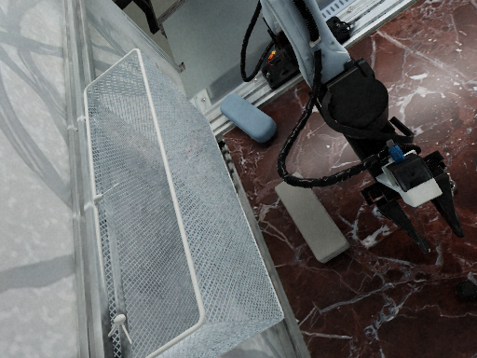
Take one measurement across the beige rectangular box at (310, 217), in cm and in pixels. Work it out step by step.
Physical span ≈ 5.8 cm
Edges: (297, 226), (325, 209)
Apparent span = √((325 - 297)² + (226 - 209)²) = 33 px
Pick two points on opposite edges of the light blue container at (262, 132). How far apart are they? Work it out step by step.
Physical span ≈ 5.7 cm
Edges: (240, 127), (256, 107)
Apparent span = √((256 - 240)² + (127 - 107)²) = 26 px
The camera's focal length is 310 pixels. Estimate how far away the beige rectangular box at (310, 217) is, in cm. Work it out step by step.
Depth = focal length · physical span / apparent span = 310 · 5.8 / 33 = 54.5 cm
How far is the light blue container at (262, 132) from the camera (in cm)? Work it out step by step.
Depth = focal length · physical span / apparent span = 310 · 5.7 / 26 = 68.0 cm
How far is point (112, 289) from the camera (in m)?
0.300
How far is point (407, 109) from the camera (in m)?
0.566
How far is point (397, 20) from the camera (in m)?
0.633
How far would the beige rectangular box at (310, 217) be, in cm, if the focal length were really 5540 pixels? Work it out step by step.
Depth = focal length · physical span / apparent span = 5540 · 5.8 / 33 = 973.7 cm
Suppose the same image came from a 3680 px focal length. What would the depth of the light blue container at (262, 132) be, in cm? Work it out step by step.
Depth = focal length · physical span / apparent span = 3680 · 5.7 / 26 = 806.8 cm
